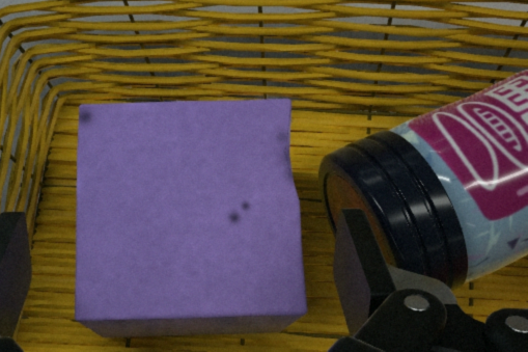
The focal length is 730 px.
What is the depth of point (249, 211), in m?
0.189
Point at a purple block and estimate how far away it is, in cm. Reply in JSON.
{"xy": [202, 219], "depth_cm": 18.9}
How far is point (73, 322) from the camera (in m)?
0.238
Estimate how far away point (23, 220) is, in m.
0.185
